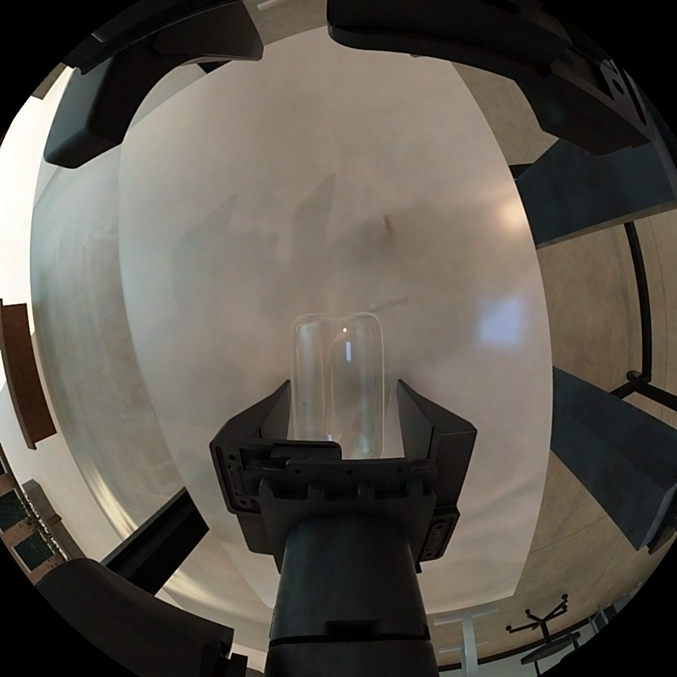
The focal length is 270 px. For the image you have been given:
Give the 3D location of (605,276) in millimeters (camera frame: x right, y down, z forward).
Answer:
(1128, -261, 719)

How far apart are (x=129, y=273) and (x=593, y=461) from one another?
797 millimetres

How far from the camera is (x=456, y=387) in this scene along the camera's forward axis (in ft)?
0.641

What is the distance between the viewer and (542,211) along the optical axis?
357 mm

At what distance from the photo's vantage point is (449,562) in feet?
0.726

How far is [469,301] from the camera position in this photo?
18.5cm

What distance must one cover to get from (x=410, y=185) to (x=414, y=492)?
0.200 m

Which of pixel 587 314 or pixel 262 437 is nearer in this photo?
pixel 262 437

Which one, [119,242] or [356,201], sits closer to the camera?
[356,201]

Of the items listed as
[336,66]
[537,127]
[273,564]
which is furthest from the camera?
[537,127]

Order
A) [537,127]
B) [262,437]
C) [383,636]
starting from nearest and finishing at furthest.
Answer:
[383,636] < [262,437] < [537,127]

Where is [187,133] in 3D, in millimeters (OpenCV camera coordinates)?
(-166, -226, 204)

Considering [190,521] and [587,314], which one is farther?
[587,314]

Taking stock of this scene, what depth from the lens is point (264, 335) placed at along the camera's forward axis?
0.217 m

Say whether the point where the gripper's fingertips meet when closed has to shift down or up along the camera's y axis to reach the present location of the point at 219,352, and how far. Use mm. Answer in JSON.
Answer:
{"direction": "up", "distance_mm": 22}

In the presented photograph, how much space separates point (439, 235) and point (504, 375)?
0.397ft

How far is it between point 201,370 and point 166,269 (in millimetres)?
109

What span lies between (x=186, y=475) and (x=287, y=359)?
21.2cm

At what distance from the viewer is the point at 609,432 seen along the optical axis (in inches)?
11.55

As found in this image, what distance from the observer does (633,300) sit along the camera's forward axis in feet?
2.269

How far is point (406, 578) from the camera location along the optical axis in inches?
2.63

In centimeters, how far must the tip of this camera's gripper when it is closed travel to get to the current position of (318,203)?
14.2

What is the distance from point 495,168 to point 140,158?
0.388 m

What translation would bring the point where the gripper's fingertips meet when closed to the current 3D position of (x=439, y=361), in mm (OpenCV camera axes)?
(73, -18, 4)

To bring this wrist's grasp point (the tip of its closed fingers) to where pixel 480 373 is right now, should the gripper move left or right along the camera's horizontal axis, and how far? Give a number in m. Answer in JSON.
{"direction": "right", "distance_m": 0.107}

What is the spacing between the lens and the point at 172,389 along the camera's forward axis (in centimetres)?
24.7

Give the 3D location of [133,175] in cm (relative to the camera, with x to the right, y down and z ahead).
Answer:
(-25.5, -20.3, 22.4)
